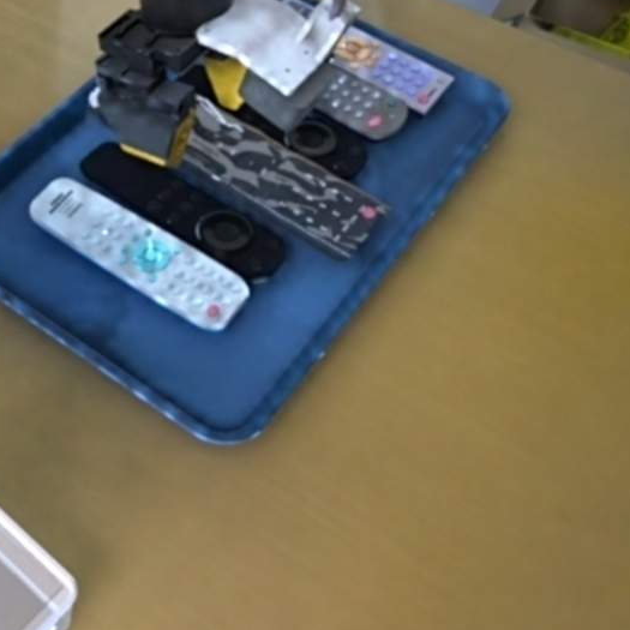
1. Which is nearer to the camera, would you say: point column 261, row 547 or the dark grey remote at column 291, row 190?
point column 261, row 547
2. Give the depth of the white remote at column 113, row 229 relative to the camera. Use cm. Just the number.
59.5
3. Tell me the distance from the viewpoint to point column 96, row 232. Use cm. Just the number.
59.2
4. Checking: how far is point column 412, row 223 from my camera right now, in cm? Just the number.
64.8
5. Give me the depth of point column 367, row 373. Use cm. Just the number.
59.5
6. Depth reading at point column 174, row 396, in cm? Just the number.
55.9
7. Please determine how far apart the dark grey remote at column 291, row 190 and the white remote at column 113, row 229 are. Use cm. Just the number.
12.0
